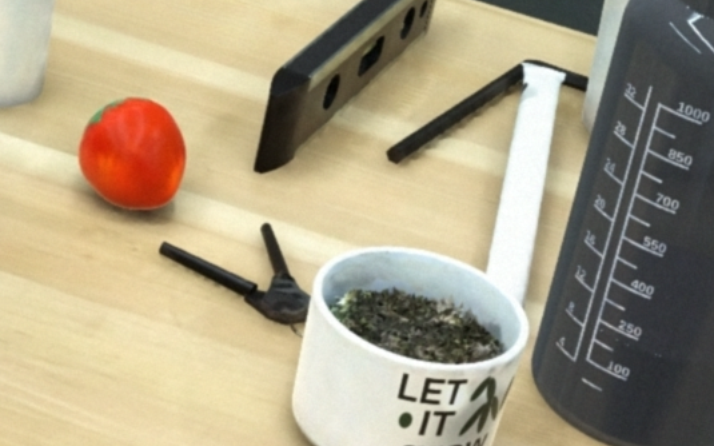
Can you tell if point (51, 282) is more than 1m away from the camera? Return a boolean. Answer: False
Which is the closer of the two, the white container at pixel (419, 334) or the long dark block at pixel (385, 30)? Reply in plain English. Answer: That's the white container.
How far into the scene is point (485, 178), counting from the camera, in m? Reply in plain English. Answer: I'd say 0.983m.
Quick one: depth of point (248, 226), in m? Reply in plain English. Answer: Looks like 0.898m.
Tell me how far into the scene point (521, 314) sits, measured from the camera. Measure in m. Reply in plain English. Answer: Somewhere near 0.770m.
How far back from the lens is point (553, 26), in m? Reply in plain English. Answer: Depth: 1.160m.
